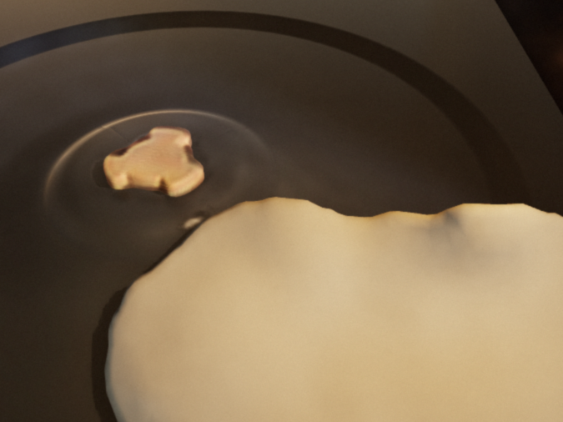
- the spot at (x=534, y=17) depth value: 27.3cm
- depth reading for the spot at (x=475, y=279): 15.3cm
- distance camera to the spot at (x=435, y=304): 15.3cm
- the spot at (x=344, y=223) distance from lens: 17.1cm
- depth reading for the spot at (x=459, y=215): 15.0cm
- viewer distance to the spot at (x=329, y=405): 13.8cm
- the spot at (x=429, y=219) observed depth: 15.8cm
